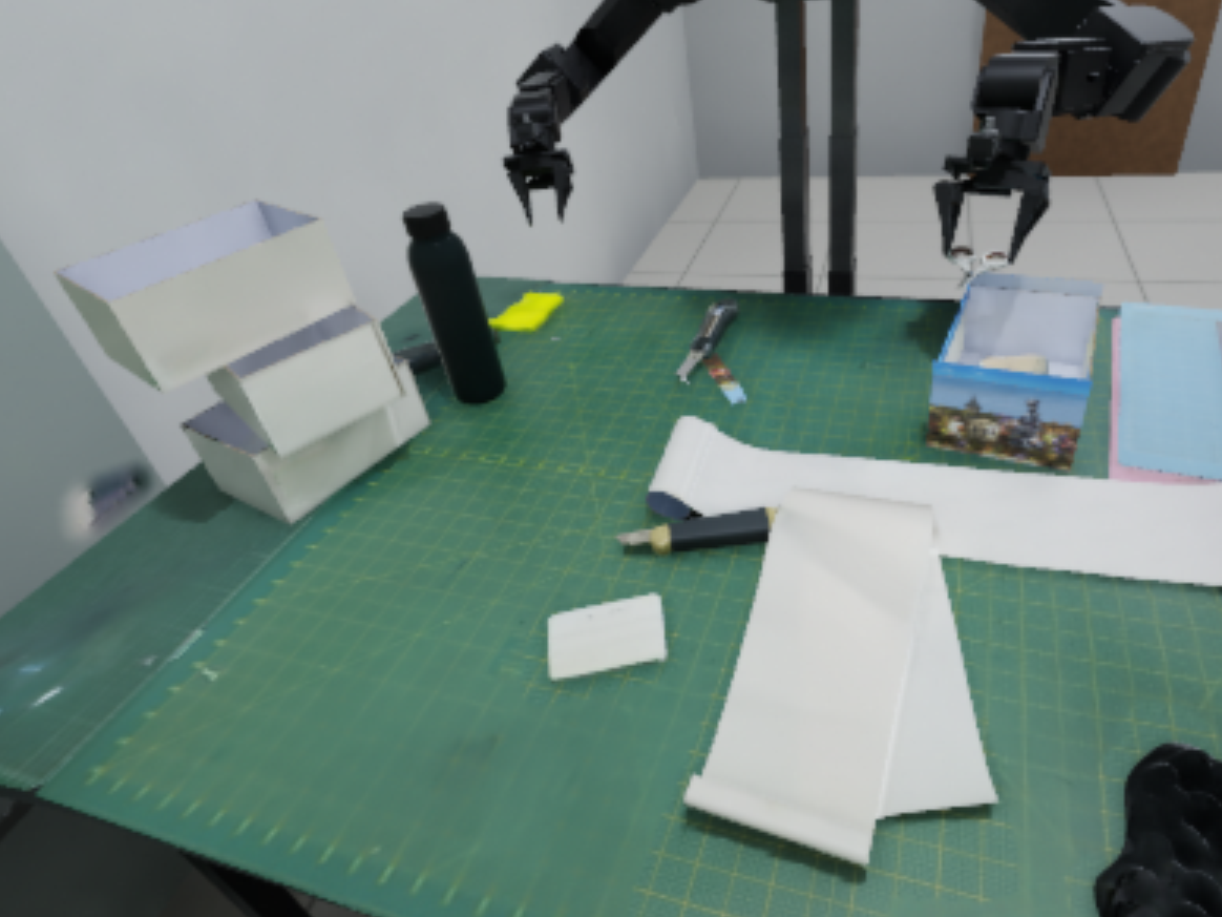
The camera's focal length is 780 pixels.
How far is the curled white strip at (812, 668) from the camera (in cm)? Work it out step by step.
Actual size ≈ 12.8 cm
Opposite edges: (740, 654), (900, 686)
Size in the image = √((900 − 740)² + (686 − 654)²) = 163 px
Distance from the camera = focal length × actual size ÷ size in the image = 780 × 12.8 ÷ 163 = 61.3 cm
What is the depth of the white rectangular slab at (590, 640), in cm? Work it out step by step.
Actual size ≈ 10.1 cm
Opposite edges: (548, 649), (664, 626)
Size in the image = √((664 − 548)² + (649 − 626)²) = 118 px
Distance from the camera = focal length × actual size ÷ size in the image = 780 × 10.1 ÷ 118 = 66.8 cm
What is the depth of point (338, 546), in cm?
80.6
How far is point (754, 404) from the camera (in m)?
0.935
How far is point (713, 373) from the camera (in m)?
0.996
